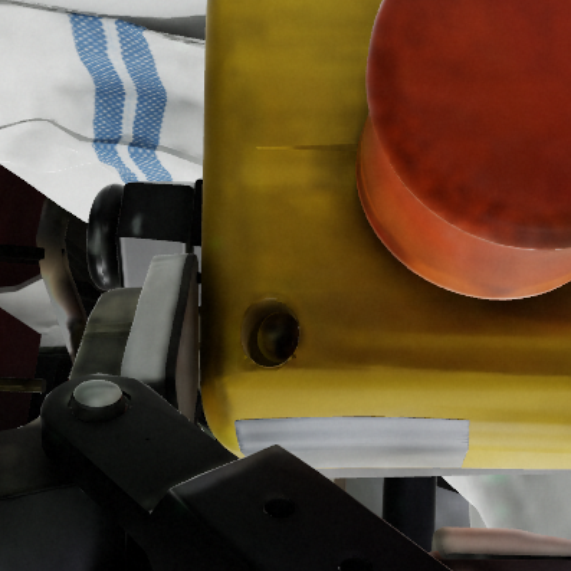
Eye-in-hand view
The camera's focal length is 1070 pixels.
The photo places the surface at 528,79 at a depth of 0.10 m.
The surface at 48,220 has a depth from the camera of 1.47 m.
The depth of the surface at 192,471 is 0.10 m.
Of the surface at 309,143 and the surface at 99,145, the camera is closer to the surface at 309,143.
